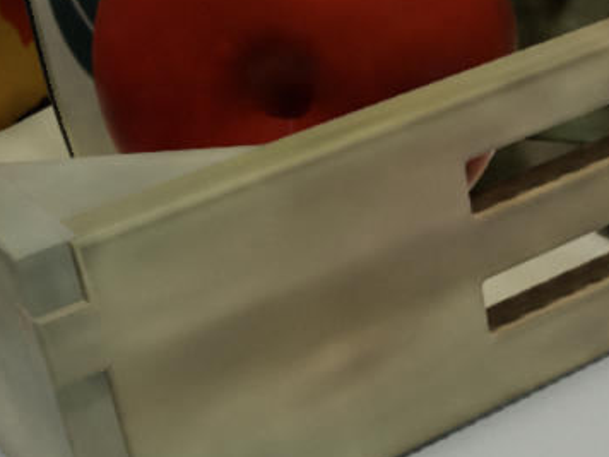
How far off is the wooden tray seen at <390, 290> from whoever took this picture? No need to be exact. -> Approximately 23cm
What's the z-distance of the spot at <35, 326> from the camera? No need to be exact. -> Approximately 20cm
Can you tell how far the spot at <214, 439> is from the camera? No need to be exact. -> Approximately 22cm
